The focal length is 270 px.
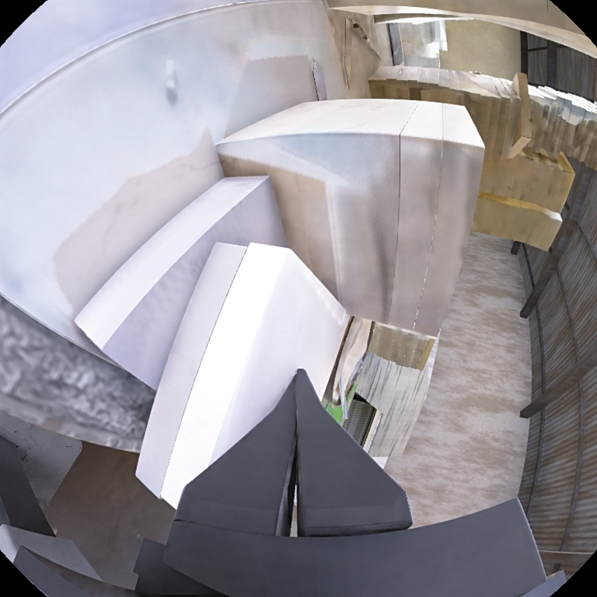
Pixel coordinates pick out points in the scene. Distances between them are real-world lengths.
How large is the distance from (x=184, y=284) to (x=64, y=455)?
846 millimetres

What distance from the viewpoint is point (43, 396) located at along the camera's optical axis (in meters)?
0.07

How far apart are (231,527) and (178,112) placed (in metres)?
0.13

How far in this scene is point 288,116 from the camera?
12.5cm

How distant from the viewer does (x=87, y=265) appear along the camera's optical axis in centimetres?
7.3

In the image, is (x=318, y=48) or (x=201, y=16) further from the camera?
(x=318, y=48)

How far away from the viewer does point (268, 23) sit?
0.338ft

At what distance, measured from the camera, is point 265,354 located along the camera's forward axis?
0.08m

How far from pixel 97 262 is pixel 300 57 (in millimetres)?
190

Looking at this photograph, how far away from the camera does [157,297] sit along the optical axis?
7.5 centimetres

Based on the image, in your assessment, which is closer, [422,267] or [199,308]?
[199,308]

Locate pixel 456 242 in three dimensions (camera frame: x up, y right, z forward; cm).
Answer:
(2.2, 6.2, 9.2)

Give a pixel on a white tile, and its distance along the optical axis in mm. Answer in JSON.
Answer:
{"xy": [167, 417], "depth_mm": 76}

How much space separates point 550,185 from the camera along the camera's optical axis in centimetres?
32.7

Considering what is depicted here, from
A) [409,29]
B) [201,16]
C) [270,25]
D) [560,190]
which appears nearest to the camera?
[201,16]

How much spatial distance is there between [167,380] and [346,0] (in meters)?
0.32

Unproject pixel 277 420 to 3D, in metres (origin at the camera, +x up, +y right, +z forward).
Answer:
(-0.034, -0.006, 0.070)

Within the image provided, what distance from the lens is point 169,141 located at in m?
0.09
